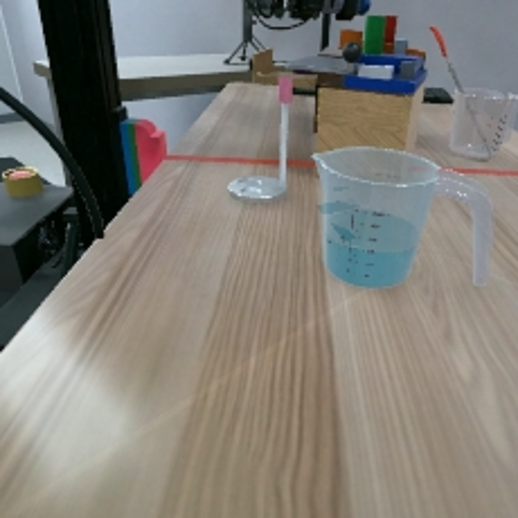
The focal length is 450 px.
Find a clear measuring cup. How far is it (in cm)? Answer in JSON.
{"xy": [386, 192], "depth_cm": 30.1}
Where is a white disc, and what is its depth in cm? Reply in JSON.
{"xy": [269, 192], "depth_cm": 49.5}
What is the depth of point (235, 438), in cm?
22.6
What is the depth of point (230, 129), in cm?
76.2
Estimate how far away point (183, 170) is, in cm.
57.1
